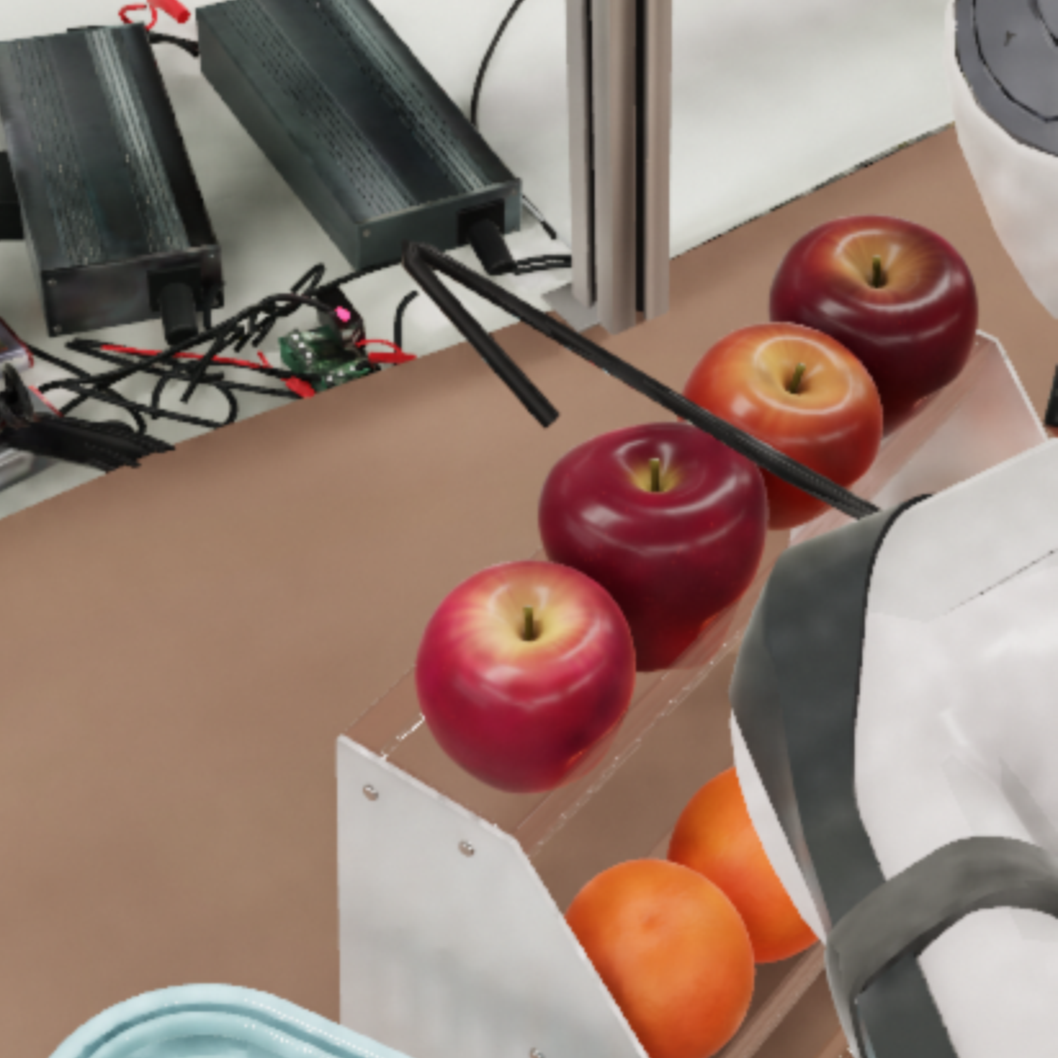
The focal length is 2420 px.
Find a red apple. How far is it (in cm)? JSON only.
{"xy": [554, 668], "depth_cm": 83.9}
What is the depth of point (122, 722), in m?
1.170
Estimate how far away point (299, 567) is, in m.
1.242
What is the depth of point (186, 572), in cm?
123.9
